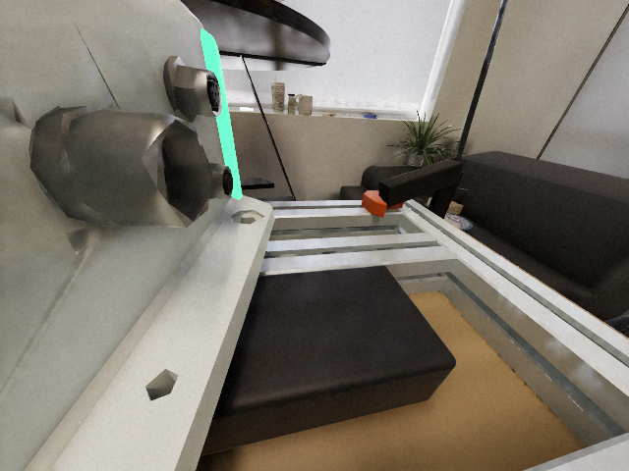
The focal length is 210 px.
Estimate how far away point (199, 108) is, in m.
0.068
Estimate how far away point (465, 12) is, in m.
1.206
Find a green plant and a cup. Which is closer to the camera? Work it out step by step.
Green plant: pixel (415, 160), depth ≈ 143.7 cm
Cup: pixel (276, 87), depth ≈ 121.1 cm
Compare the depths: 121.1 < 143.7
Answer: cup
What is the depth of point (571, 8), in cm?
100.0
